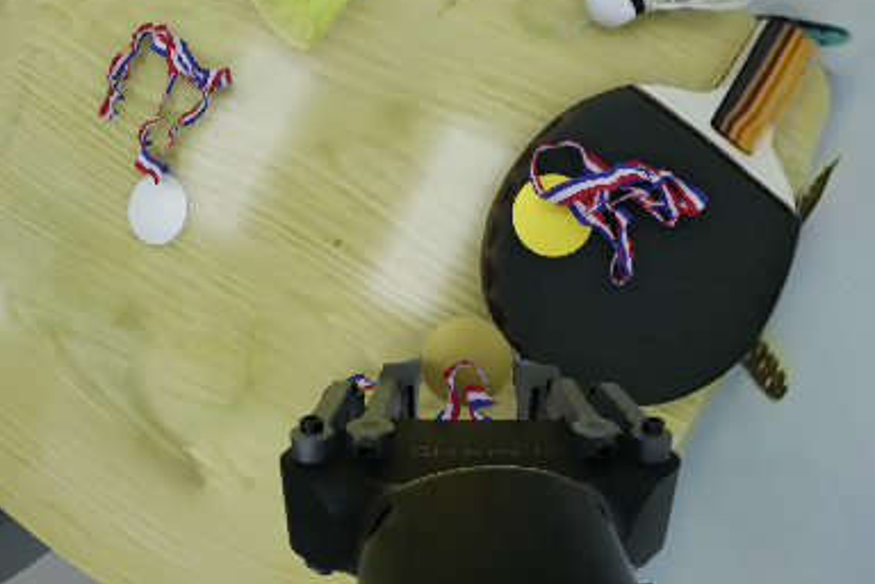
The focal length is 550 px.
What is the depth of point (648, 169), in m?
0.24
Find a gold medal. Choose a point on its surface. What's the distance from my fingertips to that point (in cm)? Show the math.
Where the fingertips would meet: at (465, 362), depth ≈ 23.4 cm
Gold medal: at (454, 343), depth ≈ 23.0 cm
Forward = object depth - fingertip depth = 23.0 - 23.4 = -0.4 cm
Right of the fingertips ≈ -0.5 cm
Down from the fingertips ≈ -0.8 cm
Total distance = sqrt(forward^2 + right^2 + down^2) = sqrt((-0.4)^2 + (-0.5)^2 + (-0.8)^2) = 1.0 cm
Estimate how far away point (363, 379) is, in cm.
26.0
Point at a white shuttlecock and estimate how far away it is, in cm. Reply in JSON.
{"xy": [625, 3], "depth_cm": 23.7}
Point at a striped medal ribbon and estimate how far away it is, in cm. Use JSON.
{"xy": [183, 58], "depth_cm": 25.7}
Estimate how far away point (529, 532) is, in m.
0.07
